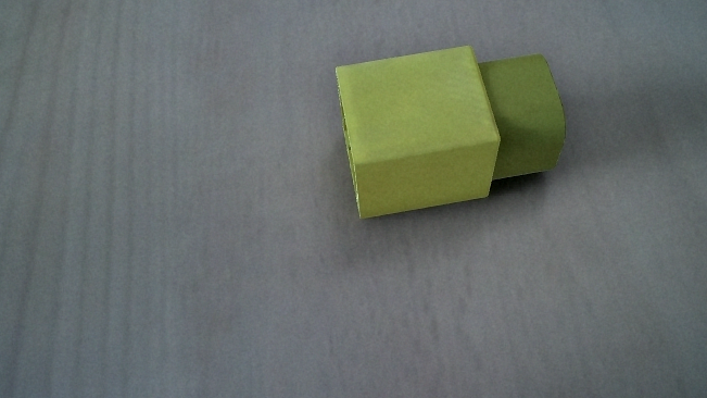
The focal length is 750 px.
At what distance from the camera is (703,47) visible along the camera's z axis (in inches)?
9.03

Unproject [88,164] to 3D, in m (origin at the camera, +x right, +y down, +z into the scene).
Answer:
(-0.078, -0.010, 0.222)

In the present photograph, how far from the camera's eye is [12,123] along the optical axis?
0.756 feet

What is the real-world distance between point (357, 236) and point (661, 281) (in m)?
0.082

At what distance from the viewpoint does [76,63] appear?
0.240m

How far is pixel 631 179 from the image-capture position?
209 mm

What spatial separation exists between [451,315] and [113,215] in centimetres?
9.9

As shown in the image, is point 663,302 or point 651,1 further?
point 651,1

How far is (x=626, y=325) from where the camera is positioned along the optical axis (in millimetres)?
190

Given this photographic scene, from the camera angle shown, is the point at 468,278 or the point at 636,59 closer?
the point at 468,278

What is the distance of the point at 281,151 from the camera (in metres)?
0.220

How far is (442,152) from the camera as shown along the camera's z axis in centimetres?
18.3

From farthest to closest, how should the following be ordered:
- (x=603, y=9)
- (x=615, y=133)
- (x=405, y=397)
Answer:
(x=603, y=9) → (x=615, y=133) → (x=405, y=397)

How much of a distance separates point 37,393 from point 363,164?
0.101m

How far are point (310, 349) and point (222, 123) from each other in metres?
0.076

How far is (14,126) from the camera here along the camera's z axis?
0.754ft

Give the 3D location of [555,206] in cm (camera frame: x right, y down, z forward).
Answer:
(5.7, 0.2, 20.7)
